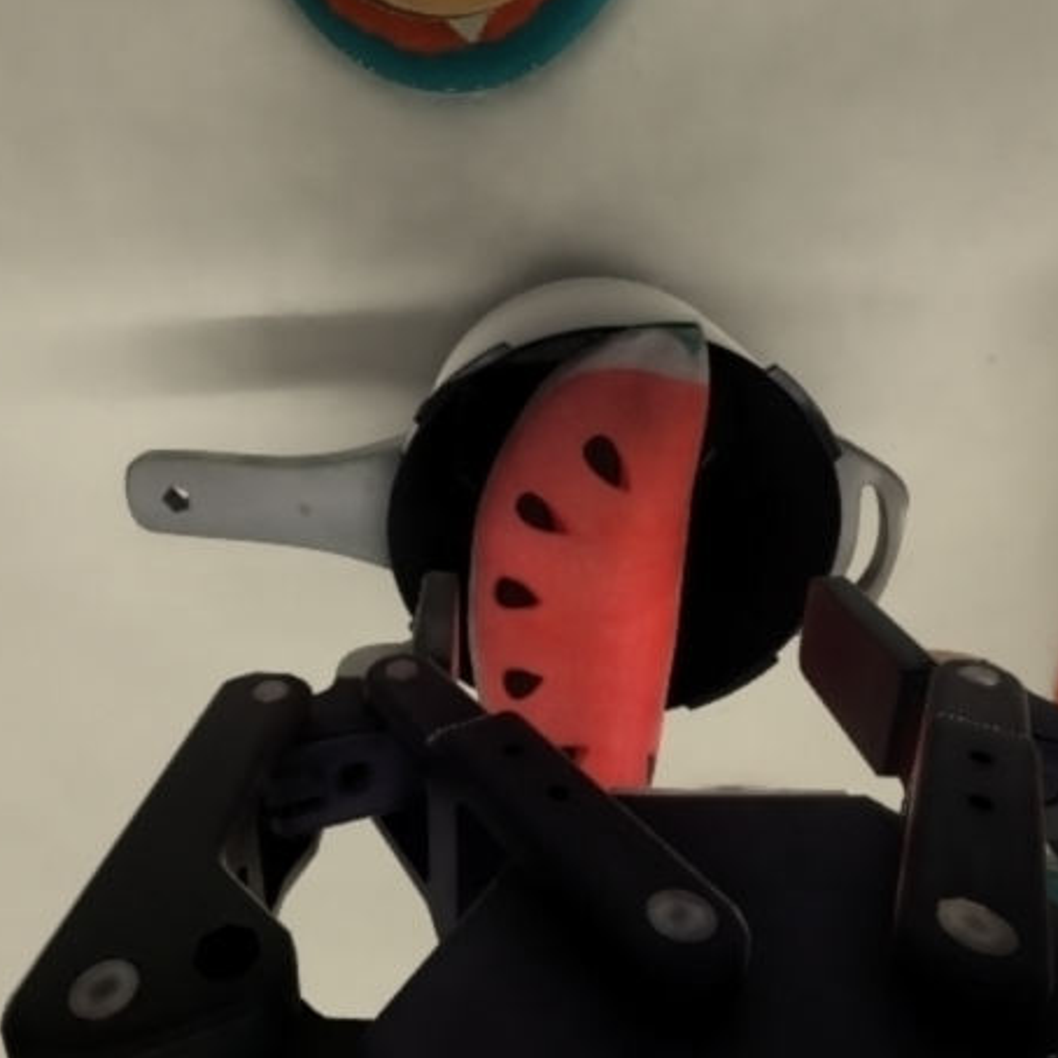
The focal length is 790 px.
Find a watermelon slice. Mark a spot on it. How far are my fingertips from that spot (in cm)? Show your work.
Where the fingertips would meet: pixel (624, 601), depth ≈ 17.0 cm
Watermelon slice: pixel (621, 408), depth ≈ 17.3 cm
Forward = object depth - fingertip depth = 17.3 - 17.0 = 0.3 cm
Right of the fingertips ≈ 0.0 cm
Down from the fingertips ≈ -4.2 cm
Total distance = sqrt(forward^2 + right^2 + down^2) = sqrt(0.3^2 + 0.0^2 + (-4.2)^2) = 4.2 cm
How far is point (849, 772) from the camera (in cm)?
35.8
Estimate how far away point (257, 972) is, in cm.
6.9
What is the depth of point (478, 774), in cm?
8.8
